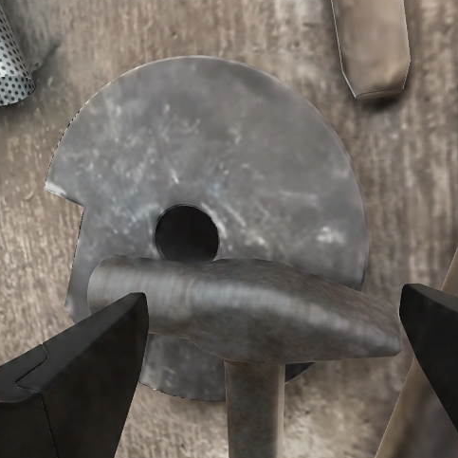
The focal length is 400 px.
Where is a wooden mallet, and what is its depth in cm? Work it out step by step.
Position in the image: (375, 29)
Endpoints: (335, 25), (404, 16)
Span in pixels = √((404 - 335)² + (25 - 16)²) = 70 px
Physical span ≈ 3.4 cm
Distance = focal length × physical span / span in pixels = 400 × 3.4 / 70 = 19.4 cm
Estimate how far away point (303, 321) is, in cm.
15.4
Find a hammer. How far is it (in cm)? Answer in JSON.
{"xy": [250, 292], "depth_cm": 15.8}
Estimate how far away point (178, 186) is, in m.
0.206
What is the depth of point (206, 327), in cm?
16.8
